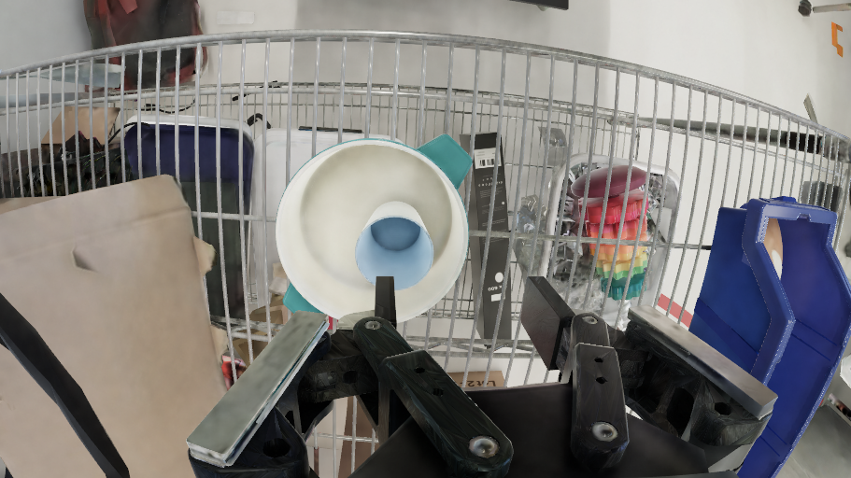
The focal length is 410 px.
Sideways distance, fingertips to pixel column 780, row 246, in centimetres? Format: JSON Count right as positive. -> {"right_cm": 34.2}
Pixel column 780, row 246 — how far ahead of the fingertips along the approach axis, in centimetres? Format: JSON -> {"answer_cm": 9.4}
